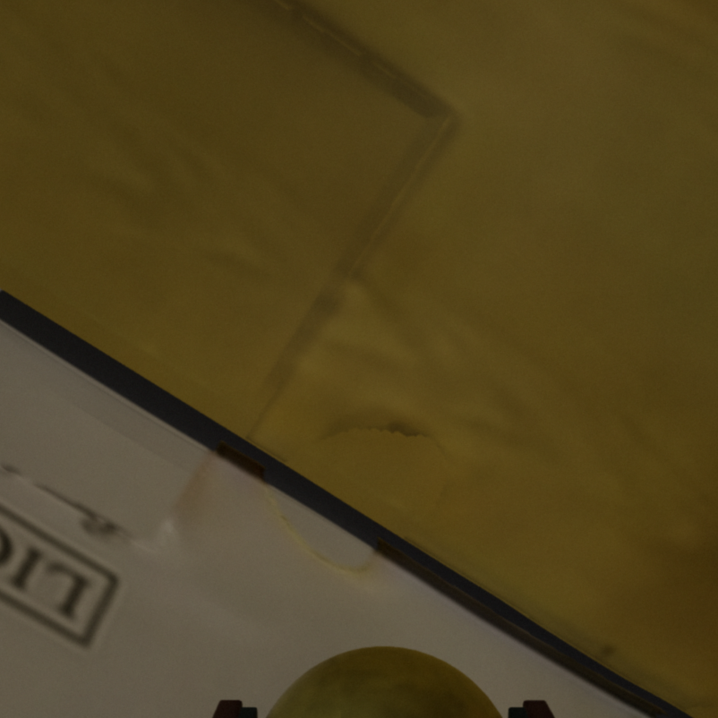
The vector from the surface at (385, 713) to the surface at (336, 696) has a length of 0.9 cm.
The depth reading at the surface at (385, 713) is 16.0 cm.
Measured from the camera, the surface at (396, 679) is 16.7 cm away.
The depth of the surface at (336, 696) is 16.5 cm.
